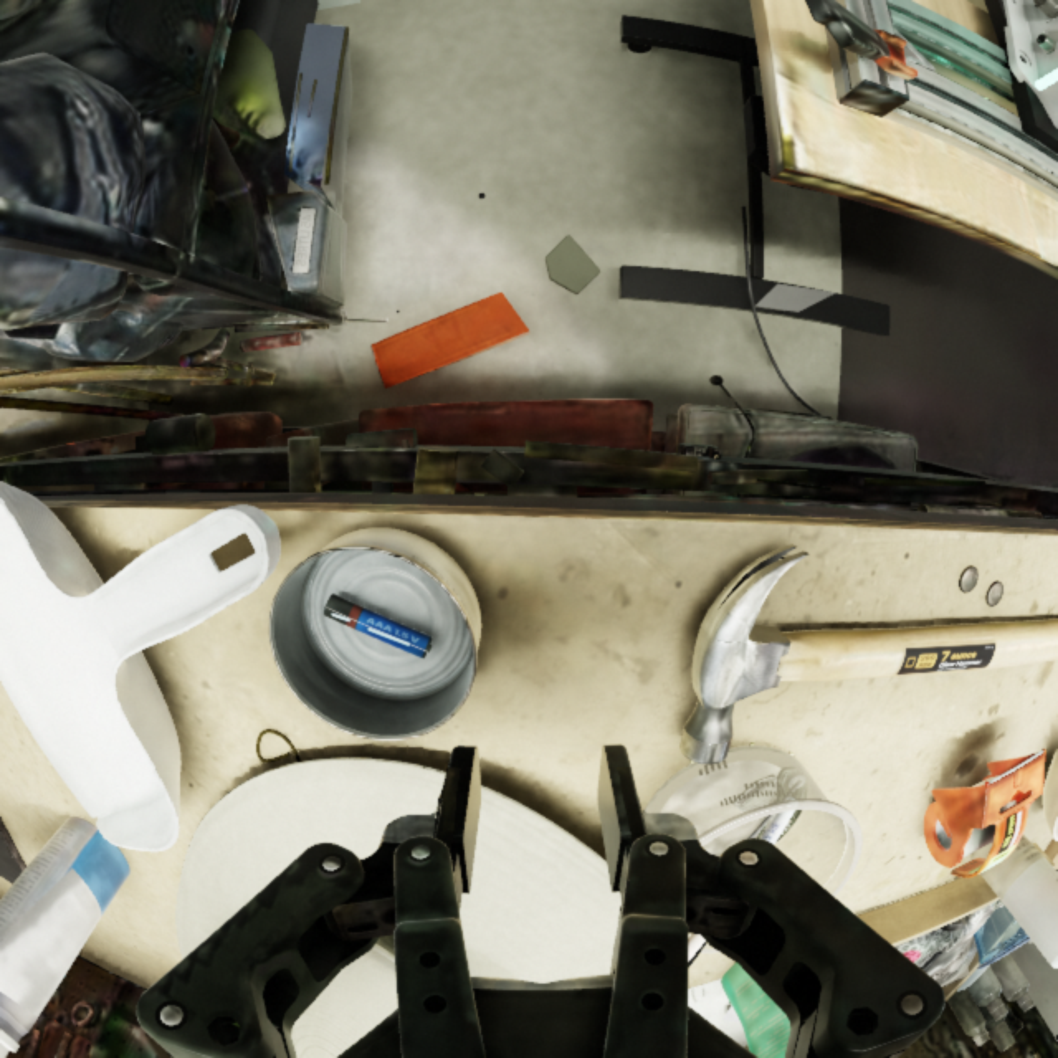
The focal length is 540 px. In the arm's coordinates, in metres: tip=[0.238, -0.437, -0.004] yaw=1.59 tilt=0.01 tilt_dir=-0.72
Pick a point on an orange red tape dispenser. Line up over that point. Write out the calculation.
Orange red tape dispenser: at (969, 814)
Where the gripper would land: (536, 632)
Gap right in the image: about 0.267 m
Gap up in the image: about -0.120 m
Image right, in the arm's axes = (cos(yaw), sin(yaw)) = (cos(1.59), sin(1.59)) = (-0.019, 1.000)
Image up, in the arm's axes = (-sin(yaw), cos(yaw)) = (-1.000, -0.019)
Move = gap right * image right + gap up * image up = 0.267 * (-0.019, 1.000) + (-0.120) * (-1.000, -0.019) = (0.115, 0.269) m
Goal = tip + move = (0.238, -0.437) + (0.115, 0.269) = (0.353, -0.168) m
Length of the move = sqrt(0.115^2 + 0.269^2) = 0.293 m
Lined up to begin with (within 0.02 m)? 0.293 >= 0.02, so no
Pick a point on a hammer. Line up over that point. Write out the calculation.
Hammer: at (729, 653)
Where the gripper would land: (536, 632)
Gap right in the image: about 0.081 m
Gap up in the image: about -0.002 m
Image right, in the arm's axes = (cos(yaw), sin(yaw)) = (cos(1.59), sin(1.59)) = (-0.019, 1.000)
Image up, in the arm's axes = (-sin(yaw), cos(yaw)) = (-1.000, -0.019)
Move = gap right * image right + gap up * image up = 0.081 * (-0.019, 1.000) + (-0.002) * (-1.000, -0.019) = (0.000, 0.081) m
Goal = tip + move = (0.238, -0.437) + (0.000, 0.081) = (0.238, -0.356) m
Length of the move = sqrt(0.000^2 + 0.081^2) = 0.081 m
Lined up to begin with (within 0.02 m)? 0.081 >= 0.02, so no
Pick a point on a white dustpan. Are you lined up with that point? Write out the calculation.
White dustpan: at (90, 647)
Where the gripper would land: (536, 632)
Gap right in the image: about -0.262 m
Gap up in the image: about -0.026 m
Image right, in the arm's axes = (cos(yaw), sin(yaw)) = (cos(1.59), sin(1.59)) = (-0.019, 1.000)
Image up, in the arm's axes = (-sin(yaw), cos(yaw)) = (-1.000, -0.019)
Move = gap right * image right + gap up * image up = -0.262 * (-0.019, 1.000) + (-0.026) * (-1.000, -0.019) = (0.031, -0.262) m
Goal = tip + move = (0.238, -0.437) + (0.031, -0.262) = (0.269, -0.699) m
Length of the move = sqrt(0.031^2 + (-0.262)^2) = 0.264 m
Lined up (within 0.02 m)? 0.264 >= 0.02, so no
